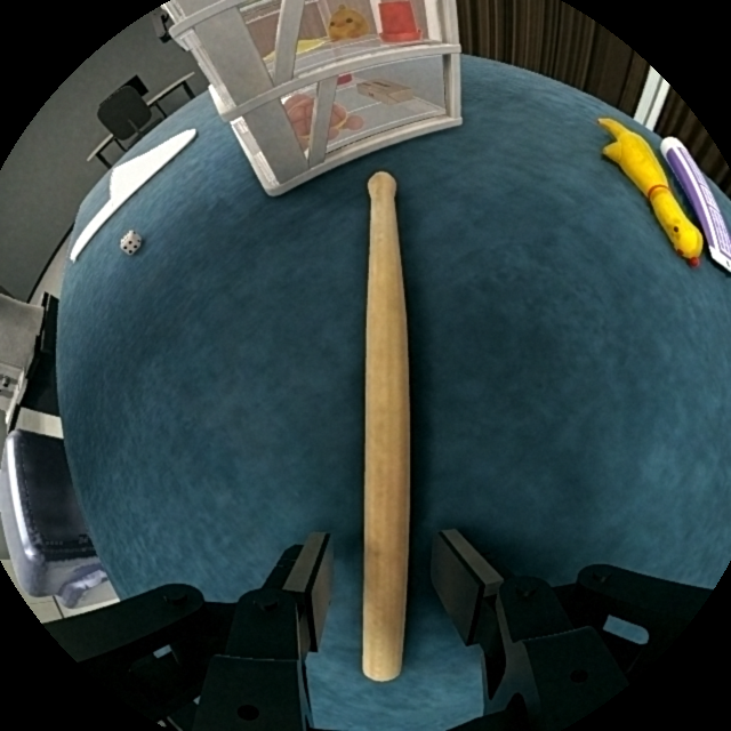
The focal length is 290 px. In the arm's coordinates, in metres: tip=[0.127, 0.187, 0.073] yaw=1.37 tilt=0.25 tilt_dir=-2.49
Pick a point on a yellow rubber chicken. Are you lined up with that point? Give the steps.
Yellow rubber chicken: at (605, 151)
Spot straight below the gripper: (389, 552)
Error right in the image ≈ 0.176 m
Error up in the image ≈ 0.227 m
Image right, in the arm's axes = (cos(yaw), sin(yaw)) = (cos(1.37), sin(1.37)) = (0.199, 0.980)
Image up, in the arm's axes = (-sin(yaw), cos(yaw)) = (-0.980, 0.199)
Move = error right × image right + error up × image up = 0.176 × (0.199, 0.980) + 0.227 × (-0.980, 0.199) = (-0.187, 0.218) m
Target = tip + move = (0.127, 0.187) + (-0.187, 0.218) = (-0.060, 0.405) m
Distance to move = √((-0.187)² + 0.218²) = 0.287 m
Lined up (within 0.02 m)? 0.287 ≥ 0.02, so no
